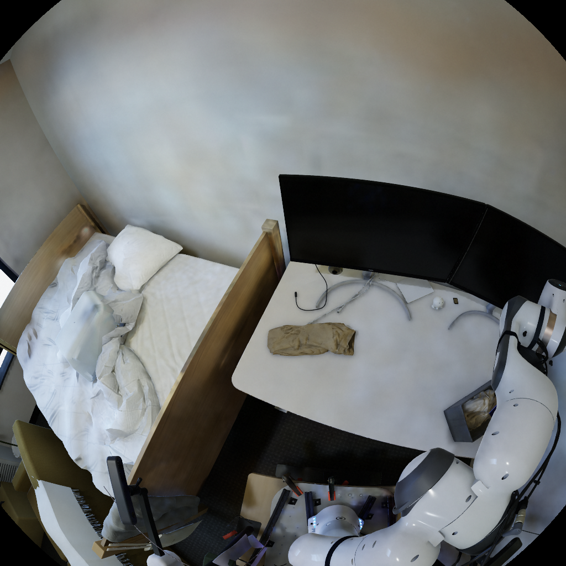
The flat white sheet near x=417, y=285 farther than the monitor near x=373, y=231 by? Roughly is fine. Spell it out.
thirty centimetres
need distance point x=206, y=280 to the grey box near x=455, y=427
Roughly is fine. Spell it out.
one hundred forty-one centimetres
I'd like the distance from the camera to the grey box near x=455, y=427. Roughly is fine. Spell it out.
sixty-one centimetres
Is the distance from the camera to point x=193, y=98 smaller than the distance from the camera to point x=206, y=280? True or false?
true
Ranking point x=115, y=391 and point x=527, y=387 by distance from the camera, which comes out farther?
point x=115, y=391
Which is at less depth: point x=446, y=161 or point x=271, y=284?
point x=446, y=161
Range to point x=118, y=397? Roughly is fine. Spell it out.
ninety-two centimetres
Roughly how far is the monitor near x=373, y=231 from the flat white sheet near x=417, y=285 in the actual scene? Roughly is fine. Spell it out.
forty-seven centimetres
